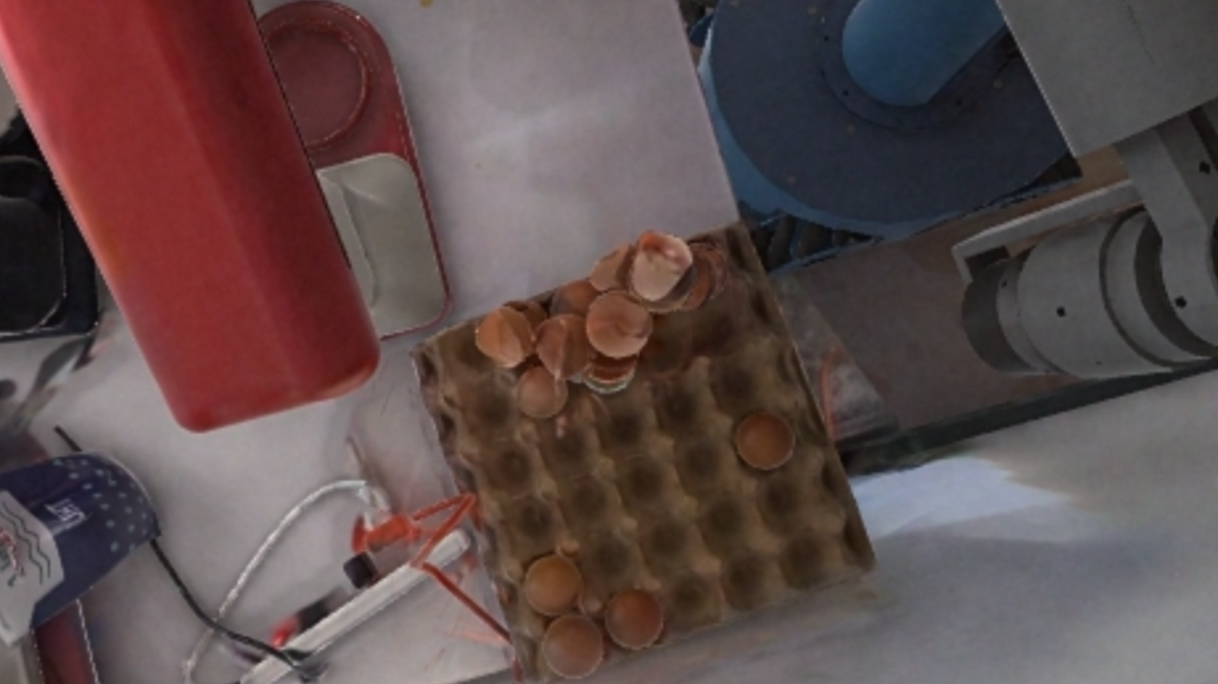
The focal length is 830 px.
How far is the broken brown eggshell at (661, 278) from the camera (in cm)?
60.7
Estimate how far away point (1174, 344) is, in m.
0.35
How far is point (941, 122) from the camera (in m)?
1.22
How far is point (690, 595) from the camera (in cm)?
67.0
